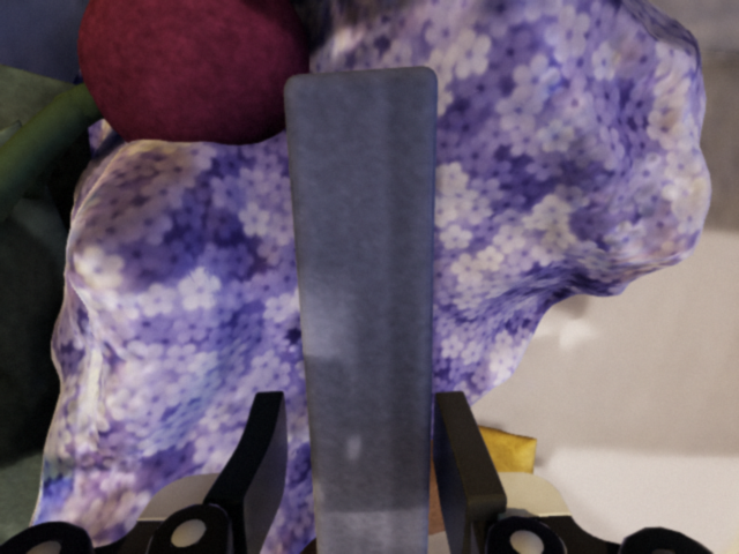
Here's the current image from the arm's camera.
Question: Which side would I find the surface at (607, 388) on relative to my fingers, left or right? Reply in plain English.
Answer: The surface at (607, 388) lies to the gripper's right.

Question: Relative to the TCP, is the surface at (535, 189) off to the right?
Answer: yes

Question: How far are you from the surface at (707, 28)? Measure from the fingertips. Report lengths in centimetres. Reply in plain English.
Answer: Straight-line range from the fingertips to the surface at (707, 28): 18.2 centimeters.

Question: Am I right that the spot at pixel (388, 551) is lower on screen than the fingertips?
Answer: Yes.

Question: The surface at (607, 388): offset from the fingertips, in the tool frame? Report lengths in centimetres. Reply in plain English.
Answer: Measured from the fingertips in the gripper's own frame, the surface at (607, 388) lies 12.6 centimeters right, 4.8 centimeters down and 9.6 centimeters forward.

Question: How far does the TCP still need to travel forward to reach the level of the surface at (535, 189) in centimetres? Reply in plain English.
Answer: Moving straight along its axis, the tool tip reaches the level of the surface at (535, 189) after 1.3 centimeters.

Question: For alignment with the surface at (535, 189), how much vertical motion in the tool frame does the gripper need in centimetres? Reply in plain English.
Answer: From the hand camera's perspective, the surface at (535, 189) is offset from the gripper centerline by 6.0 centimeters up.

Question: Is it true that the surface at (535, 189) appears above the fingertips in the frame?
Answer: Yes.

